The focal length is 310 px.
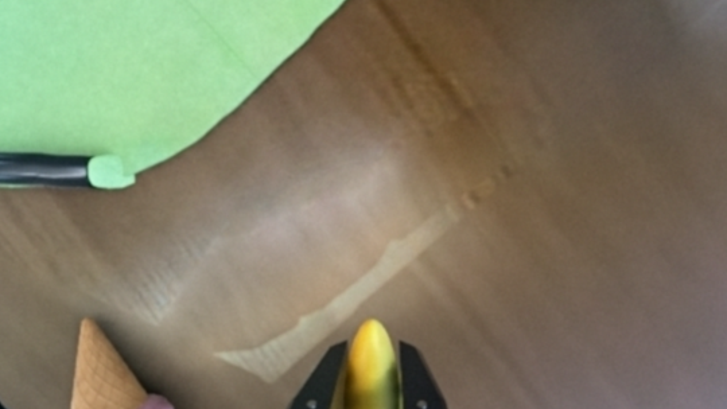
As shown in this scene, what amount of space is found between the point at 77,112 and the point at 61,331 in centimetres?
12.0

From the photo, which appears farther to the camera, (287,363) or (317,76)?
(287,363)

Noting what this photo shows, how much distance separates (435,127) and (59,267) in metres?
0.21

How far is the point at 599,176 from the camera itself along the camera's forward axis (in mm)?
147

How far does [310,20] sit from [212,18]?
0.157 feet

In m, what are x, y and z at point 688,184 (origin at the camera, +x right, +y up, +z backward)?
(0.167, 0.010, -0.143)

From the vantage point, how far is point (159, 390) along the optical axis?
0.19m

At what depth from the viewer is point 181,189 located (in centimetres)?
16.9

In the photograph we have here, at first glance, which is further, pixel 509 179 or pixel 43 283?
pixel 43 283

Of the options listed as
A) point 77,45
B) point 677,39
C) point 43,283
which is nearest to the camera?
point 677,39

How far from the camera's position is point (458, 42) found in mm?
146

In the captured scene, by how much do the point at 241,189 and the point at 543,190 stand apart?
0.16 m

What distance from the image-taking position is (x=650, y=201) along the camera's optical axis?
0.15 m

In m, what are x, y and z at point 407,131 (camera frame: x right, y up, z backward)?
(0.023, 0.038, -0.154)

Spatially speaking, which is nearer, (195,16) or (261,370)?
(195,16)

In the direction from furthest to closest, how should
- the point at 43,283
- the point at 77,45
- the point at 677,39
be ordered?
the point at 43,283 > the point at 77,45 > the point at 677,39

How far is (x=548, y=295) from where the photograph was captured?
157 mm

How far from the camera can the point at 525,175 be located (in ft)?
0.49

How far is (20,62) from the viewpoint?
166 mm

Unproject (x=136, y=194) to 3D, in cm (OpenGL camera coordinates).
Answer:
(-11.7, 0.6, -17.2)

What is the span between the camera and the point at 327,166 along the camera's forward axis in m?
0.16

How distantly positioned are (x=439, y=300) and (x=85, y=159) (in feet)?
0.63

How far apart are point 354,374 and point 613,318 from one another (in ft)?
0.47
